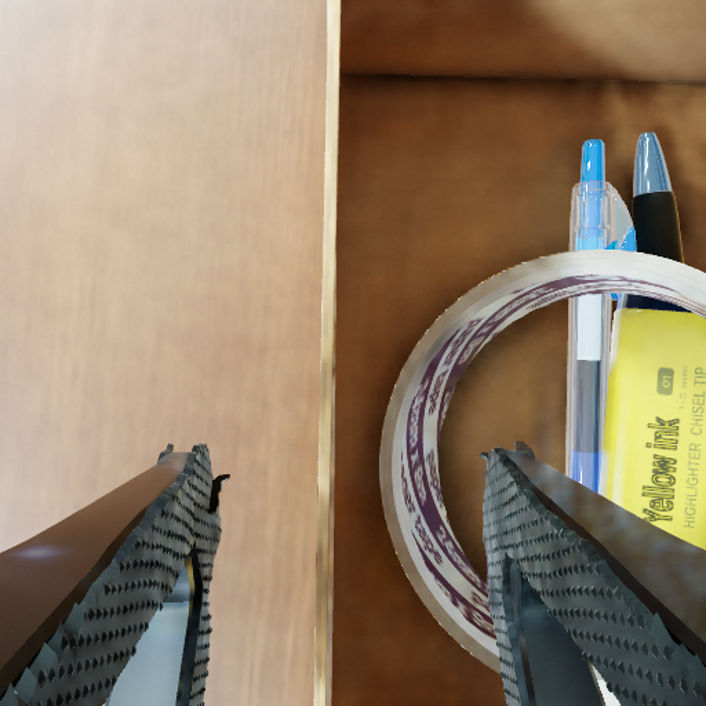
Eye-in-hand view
camera range to the white tape roll at pixel (414, 517) (millimetres): 173
pixel (228, 393) depth estimate (millimetres): 197
pixel (115, 520) ↔ the white tape roll at pixel (414, 517) distance (millimetres): 119
pixel (284, 564) depth value (millimetres): 198
pixel (608, 150) z distance from camera (millimetres): 197
pixel (477, 148) depth (millimetres): 196
